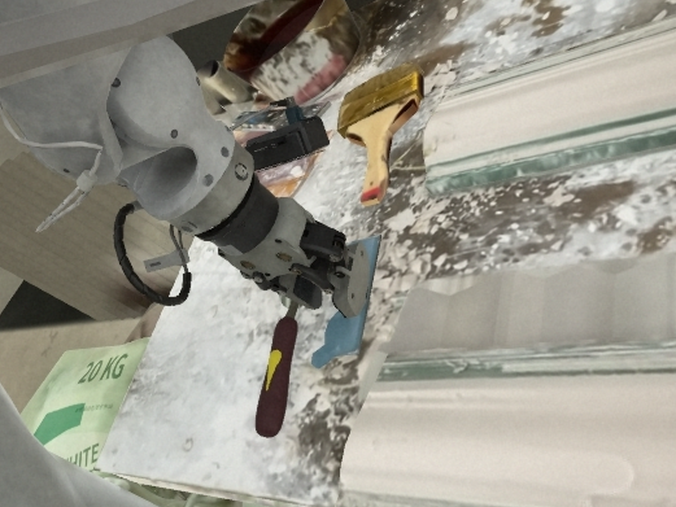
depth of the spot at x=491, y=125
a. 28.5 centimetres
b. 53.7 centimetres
b. 53.7 centimetres
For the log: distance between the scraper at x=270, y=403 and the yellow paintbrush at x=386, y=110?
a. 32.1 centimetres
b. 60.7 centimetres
a. 32.1 centimetres
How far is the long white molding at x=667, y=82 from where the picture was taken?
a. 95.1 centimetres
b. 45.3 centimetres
b. 45.3 centimetres
